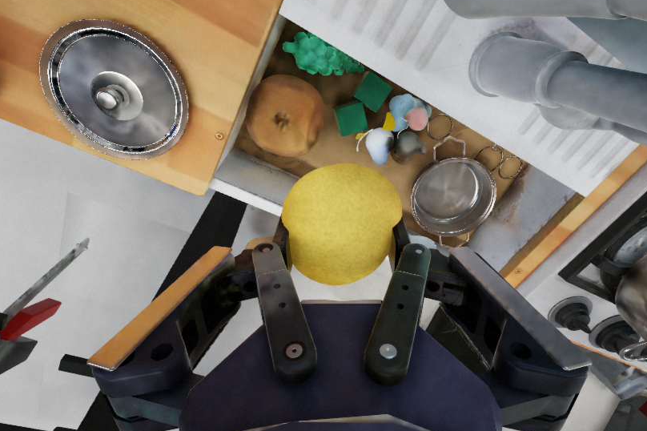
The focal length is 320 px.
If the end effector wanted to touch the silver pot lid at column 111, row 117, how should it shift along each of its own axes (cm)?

left: 17.4, then up: 4.3, then forward: 8.2

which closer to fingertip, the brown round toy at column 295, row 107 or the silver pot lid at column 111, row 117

brown round toy

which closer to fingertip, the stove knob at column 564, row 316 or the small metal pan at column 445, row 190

small metal pan

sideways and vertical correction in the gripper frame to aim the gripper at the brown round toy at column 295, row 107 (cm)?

left: 4.2, then up: 4.1

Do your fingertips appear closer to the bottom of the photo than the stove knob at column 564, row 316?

no

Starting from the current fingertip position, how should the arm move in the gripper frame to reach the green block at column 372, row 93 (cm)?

right: 3.1, then up: 4.8, then forward: 17.5

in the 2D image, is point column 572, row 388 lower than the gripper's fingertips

yes

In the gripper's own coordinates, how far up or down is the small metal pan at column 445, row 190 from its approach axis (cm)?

down: 7.3

